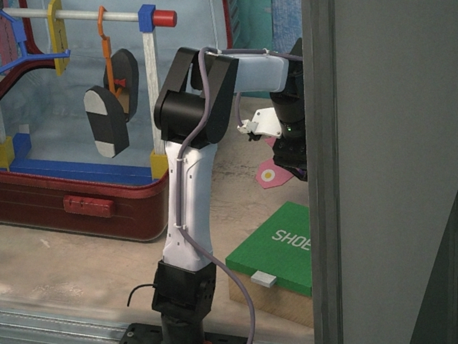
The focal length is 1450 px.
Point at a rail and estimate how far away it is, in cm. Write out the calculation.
Pixel: (171, 21)
Opposite edges: (152, 18), (177, 19)
Span in the image = sqrt((177 - 152)^2 + (19 - 18)^2) = 25 px
Actual span ≈ 4.1 cm
Depth = focal length * actual span / span in the image = 1450 * 4.1 / 25 = 237.8 cm
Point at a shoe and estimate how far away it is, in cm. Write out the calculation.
Pixel: (111, 123)
Opposite edges: (97, 85), (117, 154)
Span in the image = sqrt((117 - 97)^2 + (154 - 85)^2) = 72 px
Actual span ≈ 12.6 cm
Depth = focal length * actual span / span in the image = 1450 * 12.6 / 72 = 253.8 cm
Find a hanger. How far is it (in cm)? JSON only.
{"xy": [18, 34], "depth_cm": 225.3}
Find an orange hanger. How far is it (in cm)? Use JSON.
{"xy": [107, 42], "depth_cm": 243.0}
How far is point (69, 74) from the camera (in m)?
2.799
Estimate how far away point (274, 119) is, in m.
2.412
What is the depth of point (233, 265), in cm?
226.8
